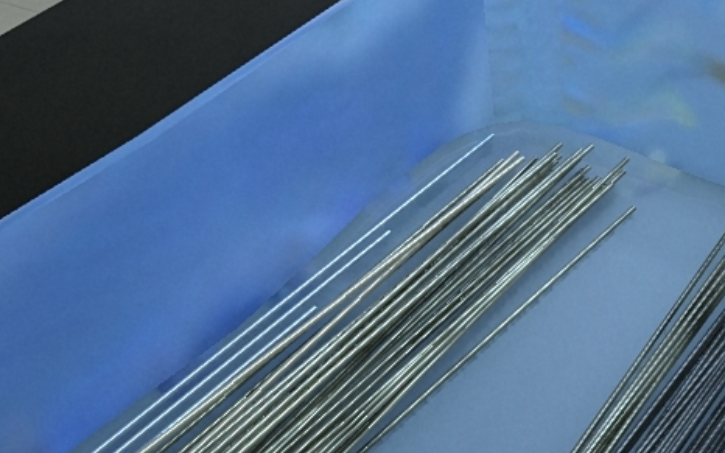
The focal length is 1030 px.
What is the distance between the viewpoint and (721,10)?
131 millimetres

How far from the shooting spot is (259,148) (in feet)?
0.439

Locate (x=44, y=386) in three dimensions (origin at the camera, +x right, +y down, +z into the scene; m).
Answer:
(-0.035, 0.018, 0.121)

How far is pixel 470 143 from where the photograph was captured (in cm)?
16.2

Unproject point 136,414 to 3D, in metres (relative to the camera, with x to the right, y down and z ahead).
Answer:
(-0.027, 0.023, 0.129)

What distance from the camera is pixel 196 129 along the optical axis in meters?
0.126

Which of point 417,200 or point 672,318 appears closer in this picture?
point 672,318

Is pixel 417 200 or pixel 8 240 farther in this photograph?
pixel 417 200

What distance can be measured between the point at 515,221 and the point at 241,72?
1.64 inches

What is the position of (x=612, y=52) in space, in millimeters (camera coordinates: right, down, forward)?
(36, -25, 147)

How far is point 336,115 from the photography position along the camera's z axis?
0.471ft

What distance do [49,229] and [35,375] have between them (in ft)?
0.055

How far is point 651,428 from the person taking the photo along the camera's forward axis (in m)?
0.114

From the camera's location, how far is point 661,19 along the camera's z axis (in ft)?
0.452

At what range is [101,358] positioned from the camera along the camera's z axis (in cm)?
12.5

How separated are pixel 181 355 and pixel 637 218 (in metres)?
0.064

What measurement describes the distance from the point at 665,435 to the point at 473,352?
0.086ft

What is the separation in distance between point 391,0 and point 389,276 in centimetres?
3.9

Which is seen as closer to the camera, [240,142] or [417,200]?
[240,142]

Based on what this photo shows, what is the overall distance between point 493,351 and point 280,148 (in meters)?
0.038

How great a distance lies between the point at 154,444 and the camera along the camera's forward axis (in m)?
0.120
